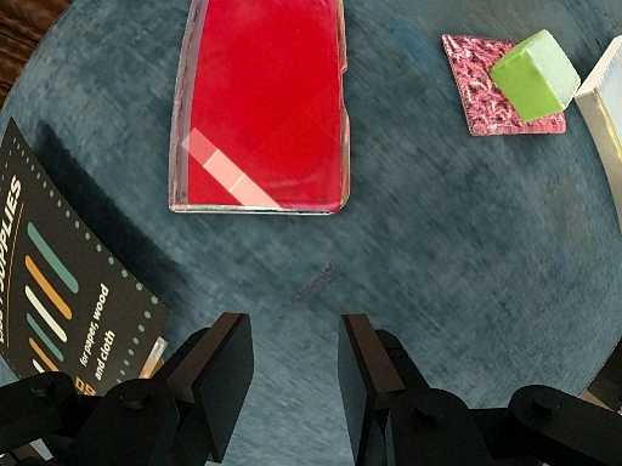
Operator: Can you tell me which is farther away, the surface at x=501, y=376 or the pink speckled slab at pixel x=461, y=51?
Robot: the surface at x=501, y=376
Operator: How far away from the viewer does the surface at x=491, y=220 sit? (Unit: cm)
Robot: 12.7 cm
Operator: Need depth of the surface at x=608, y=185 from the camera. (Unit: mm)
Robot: 124 mm
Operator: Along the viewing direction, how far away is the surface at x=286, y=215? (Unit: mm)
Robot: 127 mm
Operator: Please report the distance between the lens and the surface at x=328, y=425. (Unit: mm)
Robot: 142 mm
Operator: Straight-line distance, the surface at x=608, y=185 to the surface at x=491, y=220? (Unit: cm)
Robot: 14.5 cm
